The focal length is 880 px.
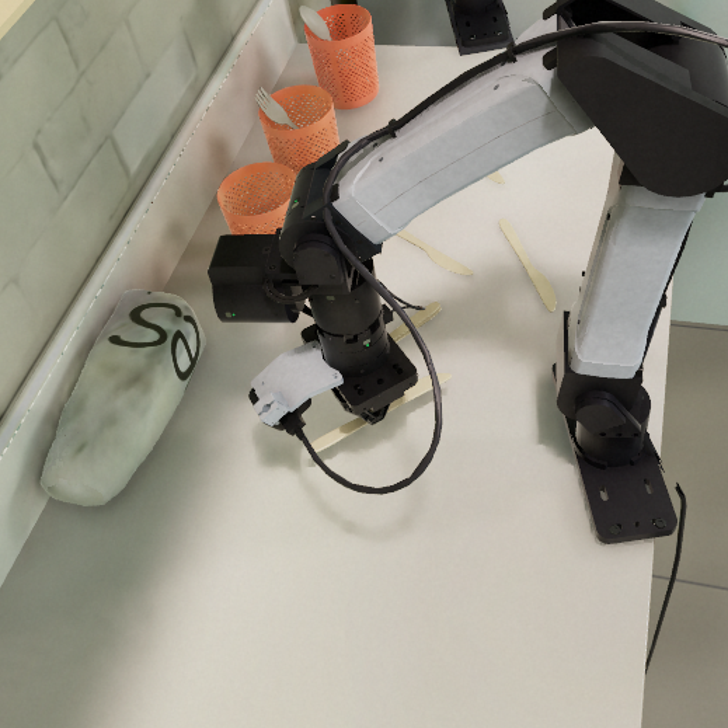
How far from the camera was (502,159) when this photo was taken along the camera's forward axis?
553 millimetres

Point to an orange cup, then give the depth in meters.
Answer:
(358, 94), 1.212 meters

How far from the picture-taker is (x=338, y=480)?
0.69m

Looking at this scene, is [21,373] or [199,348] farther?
[199,348]

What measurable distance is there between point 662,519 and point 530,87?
42.0 centimetres

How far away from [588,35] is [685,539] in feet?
4.34

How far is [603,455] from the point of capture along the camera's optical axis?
786 millimetres

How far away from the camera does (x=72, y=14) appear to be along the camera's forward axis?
0.87 meters

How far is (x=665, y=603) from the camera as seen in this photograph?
3.428 feet

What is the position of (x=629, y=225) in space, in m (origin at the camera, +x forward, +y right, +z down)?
(0.574, 0.174, -0.091)

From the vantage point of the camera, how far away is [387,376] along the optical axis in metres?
0.74

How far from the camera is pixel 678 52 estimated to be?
0.52 metres

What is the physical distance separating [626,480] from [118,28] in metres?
0.70

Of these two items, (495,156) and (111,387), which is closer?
(495,156)

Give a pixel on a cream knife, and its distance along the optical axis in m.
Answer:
(539, 282), 0.973 m

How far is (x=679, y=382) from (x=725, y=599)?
1.561ft

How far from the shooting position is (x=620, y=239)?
58.8 cm

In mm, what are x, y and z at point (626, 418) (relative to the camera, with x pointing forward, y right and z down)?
(720, 216, 45)

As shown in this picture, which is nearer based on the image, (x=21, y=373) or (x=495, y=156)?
(x=495, y=156)
